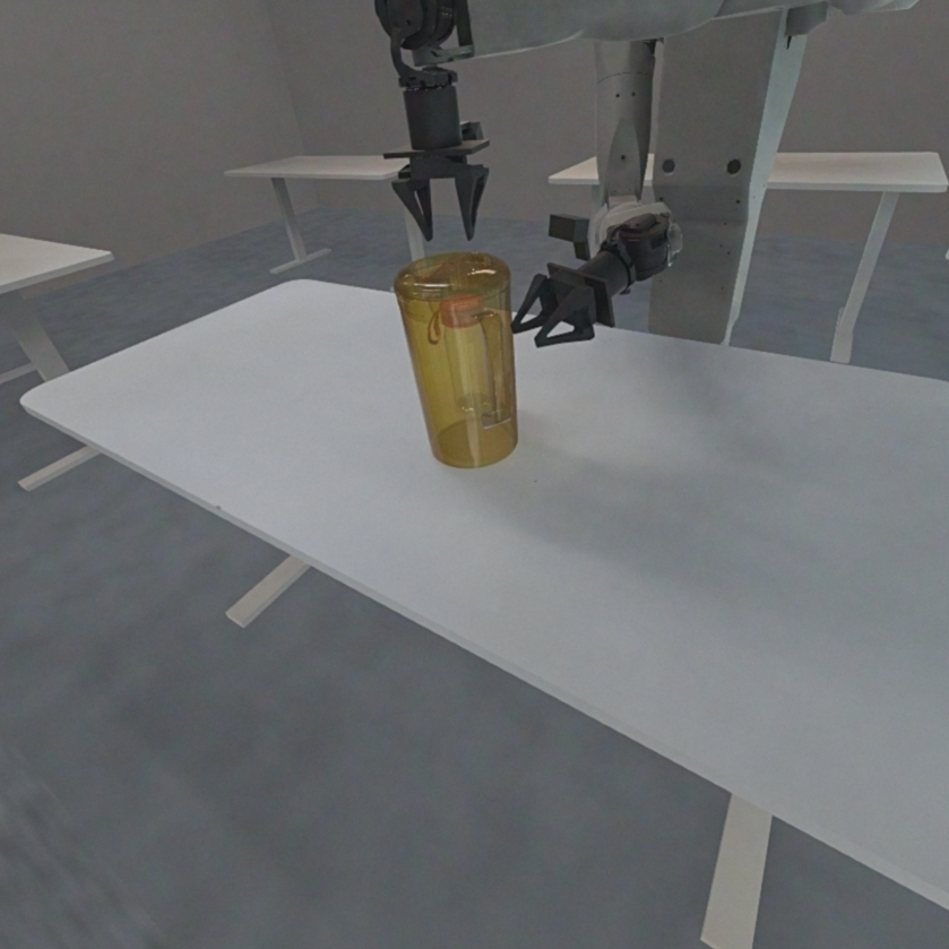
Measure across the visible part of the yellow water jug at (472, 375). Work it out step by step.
True size ≈ 13.9 cm
Edge pixels: (415, 382), (515, 370)
Size in pixels = √((515 - 415)² + (382 - 370)²) = 101 px
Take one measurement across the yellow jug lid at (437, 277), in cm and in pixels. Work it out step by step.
True size ≈ 14.4 cm
Edge pixels: (393, 282), (510, 270)
Size in pixels = √((510 - 393)² + (282 - 270)²) = 118 px
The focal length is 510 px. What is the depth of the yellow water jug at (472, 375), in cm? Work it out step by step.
Distance from the camera = focal length · true size / size in pixels = 510 · 13.9 / 101 = 70.2 cm
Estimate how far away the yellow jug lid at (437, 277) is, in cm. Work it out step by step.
Distance from the camera = focal length · true size / size in pixels = 510 · 14.4 / 118 = 62.2 cm
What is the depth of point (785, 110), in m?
1.075
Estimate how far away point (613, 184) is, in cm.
107.1
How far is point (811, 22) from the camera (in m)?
0.857
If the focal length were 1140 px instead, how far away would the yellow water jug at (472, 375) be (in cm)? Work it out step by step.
Distance from the camera = focal length · true size / size in pixels = 1140 · 13.9 / 101 = 156.9 cm
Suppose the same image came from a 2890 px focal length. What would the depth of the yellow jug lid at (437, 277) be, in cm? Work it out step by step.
Distance from the camera = focal length · true size / size in pixels = 2890 · 14.4 / 118 = 352.7 cm
